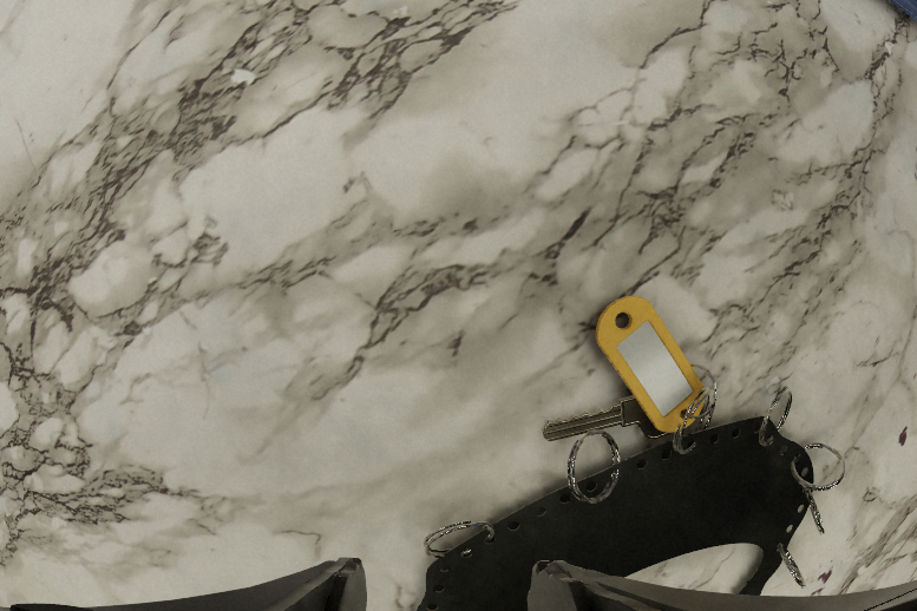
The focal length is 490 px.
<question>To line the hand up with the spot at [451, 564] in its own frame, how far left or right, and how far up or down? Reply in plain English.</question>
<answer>To line the gripper up with the spot at [451, 564] in its own frame, it should move 0.1 in to the right and 2.3 in down.</answer>
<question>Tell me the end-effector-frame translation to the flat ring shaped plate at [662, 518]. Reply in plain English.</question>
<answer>The fingertips will meet the flat ring shaped plate at [662, 518] after a gripper-frame move of 3.1 in to the right, 1.8 in down and 2.0 in forward.</answer>
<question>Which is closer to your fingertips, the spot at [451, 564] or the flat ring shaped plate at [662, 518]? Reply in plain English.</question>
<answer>It's the spot at [451, 564].</answer>
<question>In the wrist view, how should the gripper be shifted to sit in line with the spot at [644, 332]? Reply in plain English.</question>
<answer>The offset is 2.5 in to the right and 0.8 in up.</answer>
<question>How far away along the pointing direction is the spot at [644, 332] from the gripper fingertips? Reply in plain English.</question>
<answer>Estimated 2.6 in.</answer>
